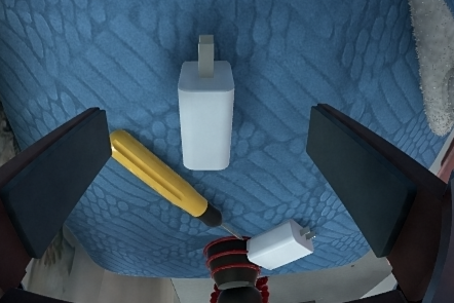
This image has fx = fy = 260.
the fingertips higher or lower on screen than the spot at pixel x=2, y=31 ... lower
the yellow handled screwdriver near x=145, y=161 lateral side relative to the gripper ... left
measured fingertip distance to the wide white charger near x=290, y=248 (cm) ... 16.0
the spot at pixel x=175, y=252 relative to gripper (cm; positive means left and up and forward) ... [3.5, -17.3, 8.7]
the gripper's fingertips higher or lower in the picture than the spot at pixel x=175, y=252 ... higher
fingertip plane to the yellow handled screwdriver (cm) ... 3.5
